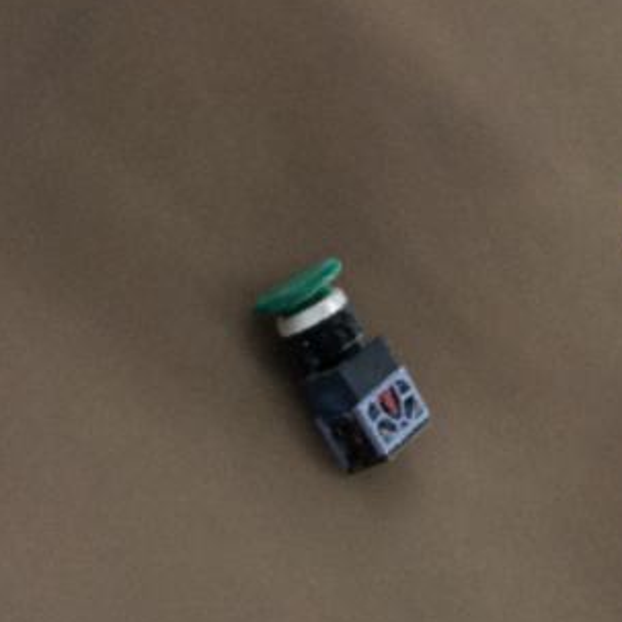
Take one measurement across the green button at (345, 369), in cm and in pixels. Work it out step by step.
Physical span ≈ 8.2 cm
Edge pixels: (292, 275), (393, 454)
Span in the image = √((393 − 292)² + (454 − 275)²) = 206 px
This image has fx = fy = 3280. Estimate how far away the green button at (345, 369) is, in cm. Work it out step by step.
Distance = focal length × physical span ÷ span in the image = 3280 × 8.2 ÷ 206 = 130.6 cm
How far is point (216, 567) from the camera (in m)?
1.243
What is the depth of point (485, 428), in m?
1.364
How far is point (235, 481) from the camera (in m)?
1.266
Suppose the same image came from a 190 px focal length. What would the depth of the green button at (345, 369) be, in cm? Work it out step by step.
Distance = focal length × physical span ÷ span in the image = 190 × 8.2 ÷ 206 = 7.6 cm
